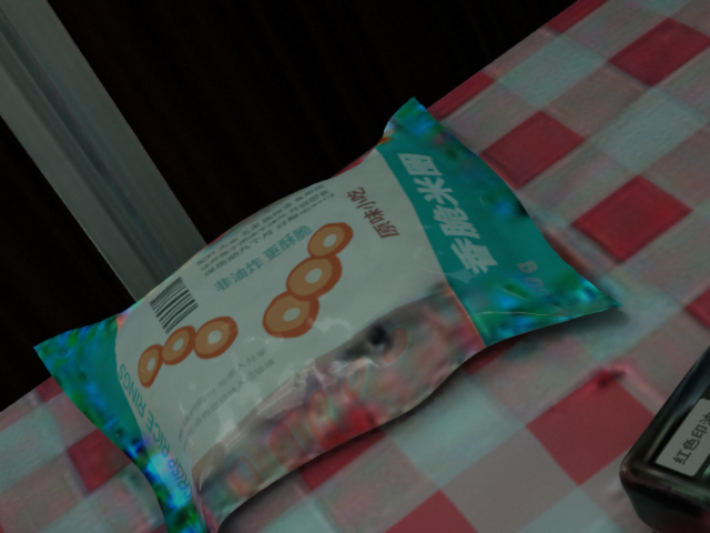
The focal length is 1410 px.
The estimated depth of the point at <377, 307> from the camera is 583 millimeters.
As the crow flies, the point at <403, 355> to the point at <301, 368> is 42 millimeters.
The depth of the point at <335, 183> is 651 millimeters.
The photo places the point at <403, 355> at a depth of 572 millimeters.
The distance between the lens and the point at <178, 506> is 581 millimeters.
